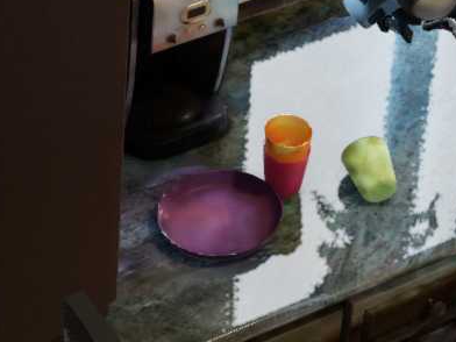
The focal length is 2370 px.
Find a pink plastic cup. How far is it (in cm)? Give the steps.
Position in the image: (289, 182)
Edges: (264, 168), (304, 171)
Size in the image = sqrt((304 - 264)^2 + (171 - 168)^2) = 40 px
True size: about 6.4 cm
Distance from the camera = focal length * true size / size in the image = 2370 * 6.4 / 40 = 379.2 cm
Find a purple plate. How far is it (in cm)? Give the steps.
Position in the image: (211, 199)
Edges: (157, 215), (282, 215)
Size in the image = 282 - 157 = 125 px
True size: about 19.6 cm
Distance from the camera = focal length * true size / size in the image = 2370 * 19.6 / 125 = 371.6 cm
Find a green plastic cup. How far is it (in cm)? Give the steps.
Position in the image: (380, 179)
Edges: (357, 139), (387, 198)
Size in the image = sqrt((387 - 357)^2 + (198 - 139)^2) = 66 px
True size: about 10.5 cm
Distance from the camera = focal length * true size / size in the image = 2370 * 10.5 / 66 = 377.0 cm
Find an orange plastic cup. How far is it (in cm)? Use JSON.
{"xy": [296, 135], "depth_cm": 375.1}
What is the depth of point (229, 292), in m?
3.586
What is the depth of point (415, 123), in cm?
392.5
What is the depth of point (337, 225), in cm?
372.1
